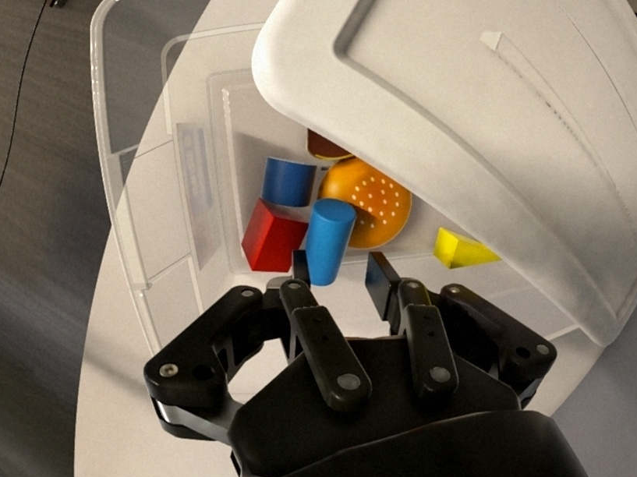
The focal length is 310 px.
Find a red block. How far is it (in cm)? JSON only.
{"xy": [284, 229], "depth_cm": 19.8}
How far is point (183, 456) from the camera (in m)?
0.34
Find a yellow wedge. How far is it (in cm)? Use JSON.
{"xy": [465, 252], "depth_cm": 20.5}
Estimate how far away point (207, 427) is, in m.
0.07
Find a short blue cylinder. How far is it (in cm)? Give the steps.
Position in the image: (283, 178)
Edges: (263, 179), (313, 187)
Size in the image = sqrt((313 - 263)^2 + (187 - 179)^2) = 51 px
Actual size ≈ 3.5 cm
Distance from the camera = focal length * actual size / size in the image = 310 * 3.5 / 51 = 21.3 cm
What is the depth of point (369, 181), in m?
0.20
